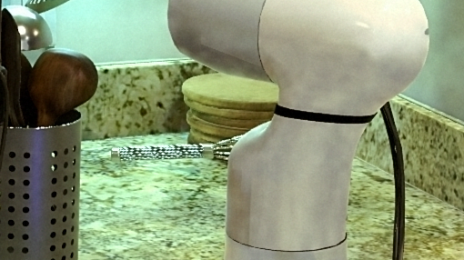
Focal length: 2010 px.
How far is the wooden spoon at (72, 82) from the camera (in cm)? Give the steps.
Physical span ≈ 7.8 cm
Opposite edges: (29, 92), (98, 77)
Apparent span = sqrt((98 - 29)^2 + (92 - 77)^2) = 71 px
Distance from the camera = focal length * physical span / apparent span = 2010 * 7.8 / 71 = 220.8 cm
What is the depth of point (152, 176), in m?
2.597
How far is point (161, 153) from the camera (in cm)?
259.0
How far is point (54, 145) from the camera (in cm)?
211.8
